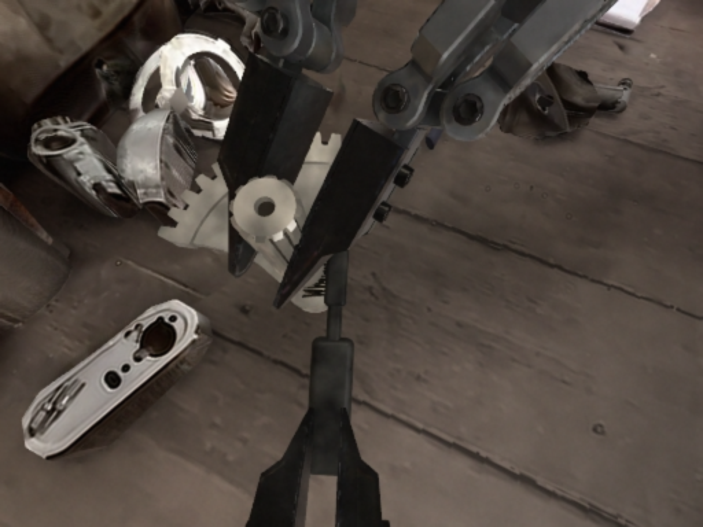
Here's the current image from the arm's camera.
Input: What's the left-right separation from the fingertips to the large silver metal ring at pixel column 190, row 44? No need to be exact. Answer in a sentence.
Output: To line the gripper up with the large silver metal ring at pixel column 190, row 44, it needs to move 15 centimeters left.
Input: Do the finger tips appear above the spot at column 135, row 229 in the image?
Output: No.
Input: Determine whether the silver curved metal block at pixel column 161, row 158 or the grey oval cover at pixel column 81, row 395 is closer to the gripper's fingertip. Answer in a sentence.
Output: Between the grey oval cover at pixel column 81, row 395 and the silver curved metal block at pixel column 161, row 158, the end-of-arm tool is nearest to the grey oval cover.
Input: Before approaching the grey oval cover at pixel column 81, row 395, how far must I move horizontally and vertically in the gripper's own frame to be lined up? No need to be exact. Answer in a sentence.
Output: The in-plane displacement from the gripper axis to the grey oval cover at pixel column 81, row 395 amounts to 18 centimeters left and 7 centimeters down.
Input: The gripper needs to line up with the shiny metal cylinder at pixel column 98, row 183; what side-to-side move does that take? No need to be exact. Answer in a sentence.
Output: Measured left/right from the fingertips, the shiny metal cylinder at pixel column 98, row 183 sits 20 centimeters left.
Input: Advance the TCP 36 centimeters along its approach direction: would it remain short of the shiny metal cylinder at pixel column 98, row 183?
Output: No.
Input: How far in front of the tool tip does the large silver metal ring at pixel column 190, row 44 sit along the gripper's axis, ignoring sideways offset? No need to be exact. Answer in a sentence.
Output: The forward distance from the fingertips along the approach axis to the large silver metal ring at pixel column 190, row 44 is 28 centimeters.
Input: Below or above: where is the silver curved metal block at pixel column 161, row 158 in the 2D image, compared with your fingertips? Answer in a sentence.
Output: The silver curved metal block at pixel column 161, row 158 appears above the fingertips in the 2D image.
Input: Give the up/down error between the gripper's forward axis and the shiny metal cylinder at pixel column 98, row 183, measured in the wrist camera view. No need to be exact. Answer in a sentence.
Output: In the eye-in-hand camera, the up/down gap between the gripper's aim and the shiny metal cylinder at pixel column 98, row 183 is 6 centimeters up.
